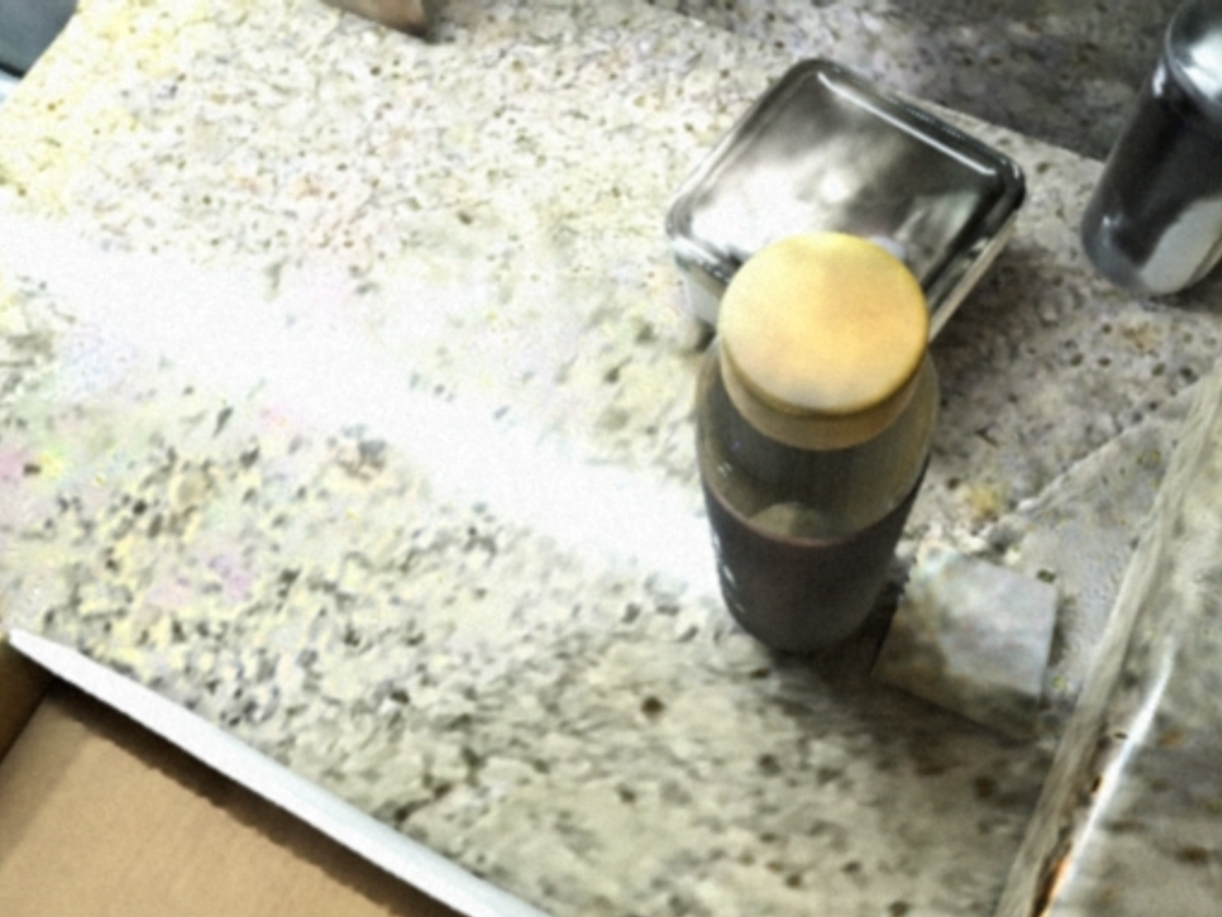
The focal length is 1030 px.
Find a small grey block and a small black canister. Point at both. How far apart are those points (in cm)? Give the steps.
Small grey block: at (953, 619), depth ≈ 43.5 cm
Small black canister: at (1177, 225), depth ≈ 43.6 cm
Offset across the image ≈ 19.3 cm
Depth offset = 43.6 - 43.5 = 0.1 cm
Total distance = √(offset across the image² + depth offset²) = √(19.3² + 0.1²) = 19.3 cm
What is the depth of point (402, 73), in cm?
55.9
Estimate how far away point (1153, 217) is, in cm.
43.9
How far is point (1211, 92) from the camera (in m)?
0.37
